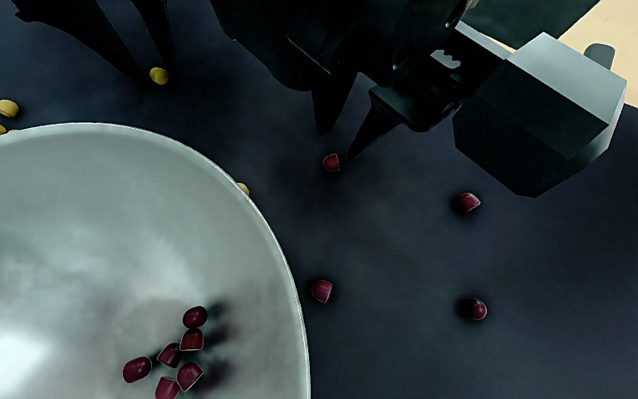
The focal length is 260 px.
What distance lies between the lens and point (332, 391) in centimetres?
16.2

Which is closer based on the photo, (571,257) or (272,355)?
(272,355)

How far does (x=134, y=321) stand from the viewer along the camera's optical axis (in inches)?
6.97

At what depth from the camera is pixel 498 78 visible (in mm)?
82

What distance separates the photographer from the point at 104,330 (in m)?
0.17

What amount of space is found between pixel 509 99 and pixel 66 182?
0.21 metres

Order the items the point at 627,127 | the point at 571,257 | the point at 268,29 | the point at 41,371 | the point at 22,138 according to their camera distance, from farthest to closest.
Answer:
1. the point at 627,127
2. the point at 571,257
3. the point at 41,371
4. the point at 22,138
5. the point at 268,29

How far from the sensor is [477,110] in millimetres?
86

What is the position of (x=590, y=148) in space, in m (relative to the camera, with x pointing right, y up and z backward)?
(0.077, 0.015, -0.075)

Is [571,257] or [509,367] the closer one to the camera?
[509,367]

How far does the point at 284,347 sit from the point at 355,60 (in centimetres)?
12.4

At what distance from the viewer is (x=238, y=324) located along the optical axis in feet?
0.53

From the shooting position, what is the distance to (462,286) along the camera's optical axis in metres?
0.18

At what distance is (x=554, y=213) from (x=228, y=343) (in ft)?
0.80

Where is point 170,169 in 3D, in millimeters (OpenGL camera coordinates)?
(-79, 16, -140)

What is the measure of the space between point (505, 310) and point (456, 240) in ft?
0.17

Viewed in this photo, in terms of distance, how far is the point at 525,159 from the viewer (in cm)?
8.3

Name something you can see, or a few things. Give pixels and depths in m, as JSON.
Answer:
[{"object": "red candy", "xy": [193, 371], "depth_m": 0.151}]
